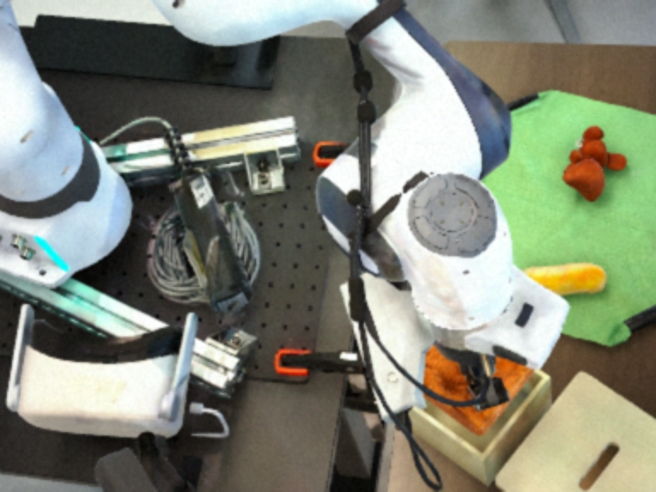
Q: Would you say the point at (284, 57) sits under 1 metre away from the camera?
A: no
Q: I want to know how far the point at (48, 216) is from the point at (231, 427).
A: 0.31 metres
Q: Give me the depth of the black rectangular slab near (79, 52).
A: 1.92 metres
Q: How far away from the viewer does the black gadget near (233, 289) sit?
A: 1.67 metres
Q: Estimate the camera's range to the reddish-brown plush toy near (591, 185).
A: 1.70 metres
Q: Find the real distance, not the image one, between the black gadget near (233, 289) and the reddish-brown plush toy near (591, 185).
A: 0.42 metres
